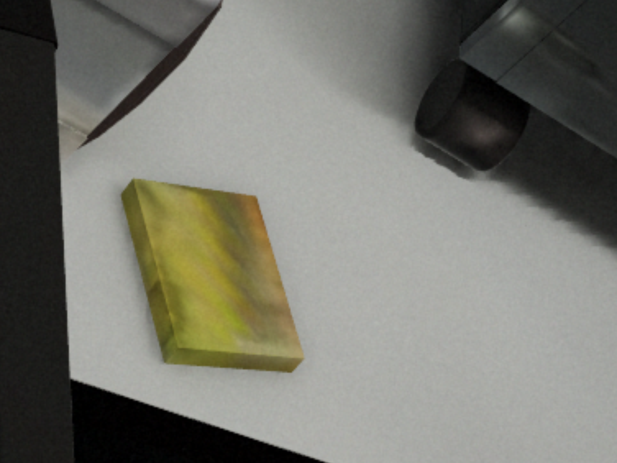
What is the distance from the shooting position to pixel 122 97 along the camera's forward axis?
0.978 meters

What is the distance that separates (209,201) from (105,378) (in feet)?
0.403

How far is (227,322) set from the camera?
1.013 metres

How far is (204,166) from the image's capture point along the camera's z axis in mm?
1084

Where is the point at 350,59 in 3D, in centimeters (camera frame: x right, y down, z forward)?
(2.3, -9.4, 120.6)

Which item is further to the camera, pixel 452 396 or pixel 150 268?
pixel 452 396

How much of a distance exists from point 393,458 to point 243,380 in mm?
87

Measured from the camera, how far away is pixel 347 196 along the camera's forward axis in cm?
113.9

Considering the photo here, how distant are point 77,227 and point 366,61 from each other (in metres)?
0.265

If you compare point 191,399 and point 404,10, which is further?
point 404,10

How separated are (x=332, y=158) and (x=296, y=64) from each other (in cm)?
6.0

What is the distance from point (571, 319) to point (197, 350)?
0.929ft

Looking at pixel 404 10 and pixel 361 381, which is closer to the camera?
pixel 361 381

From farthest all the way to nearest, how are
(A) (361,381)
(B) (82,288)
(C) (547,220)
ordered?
(C) (547,220), (A) (361,381), (B) (82,288)

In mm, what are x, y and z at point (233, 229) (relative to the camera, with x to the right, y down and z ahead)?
(-36, -1, 1052)

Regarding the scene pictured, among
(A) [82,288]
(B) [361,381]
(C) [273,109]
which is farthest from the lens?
(C) [273,109]

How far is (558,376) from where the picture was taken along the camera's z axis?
1.165m

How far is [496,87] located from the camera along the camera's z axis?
1.181 meters

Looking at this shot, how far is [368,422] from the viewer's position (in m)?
1.055

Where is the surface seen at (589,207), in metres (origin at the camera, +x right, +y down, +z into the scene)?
(0.162, -0.014, 1.269)

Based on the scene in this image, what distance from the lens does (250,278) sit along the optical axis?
1.040 m

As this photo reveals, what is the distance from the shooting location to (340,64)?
3.929 ft

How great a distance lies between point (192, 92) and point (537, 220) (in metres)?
0.231
